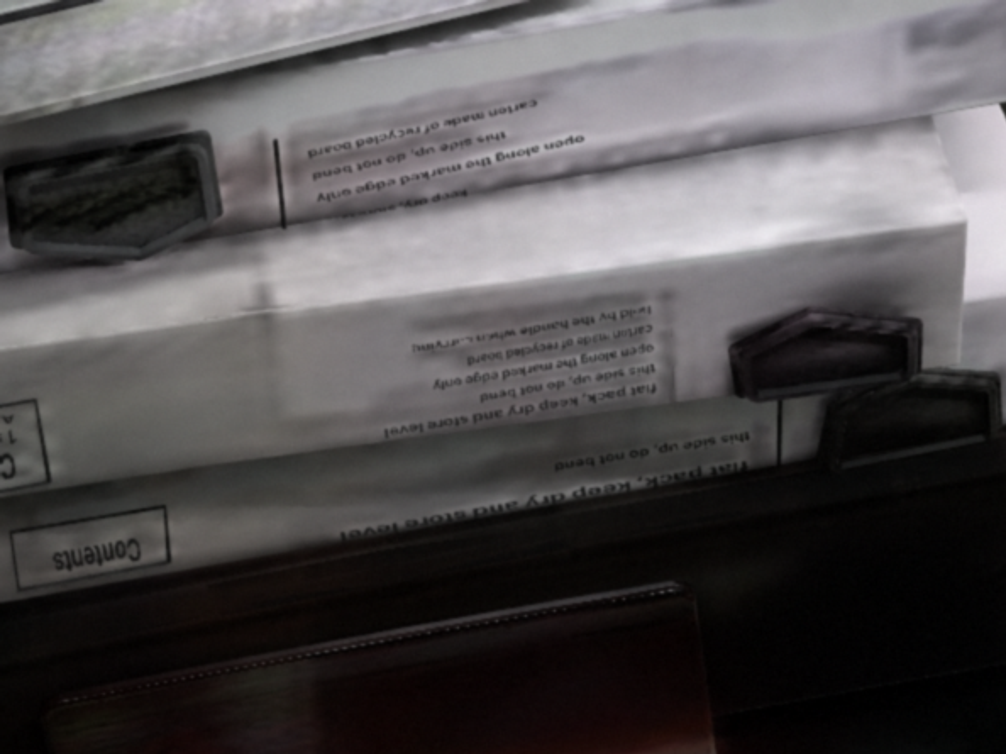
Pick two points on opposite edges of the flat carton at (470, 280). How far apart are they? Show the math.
Real size ≈ 5.8 cm
Edges: (456, 196), (495, 426)
Size in pixels = √((495 - 456)² + (426 - 196)²) = 233 px
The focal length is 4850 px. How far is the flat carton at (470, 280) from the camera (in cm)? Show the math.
Distance from the camera = focal length × real size / size in pixels = 4850 × 5.8 / 233 = 120.7 cm
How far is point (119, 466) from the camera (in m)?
1.19
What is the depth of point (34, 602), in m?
1.23
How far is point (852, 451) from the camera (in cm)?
126.2
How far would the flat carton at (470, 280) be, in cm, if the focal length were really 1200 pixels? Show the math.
Distance from the camera = focal length × real size / size in pixels = 1200 × 5.8 / 233 = 29.9 cm
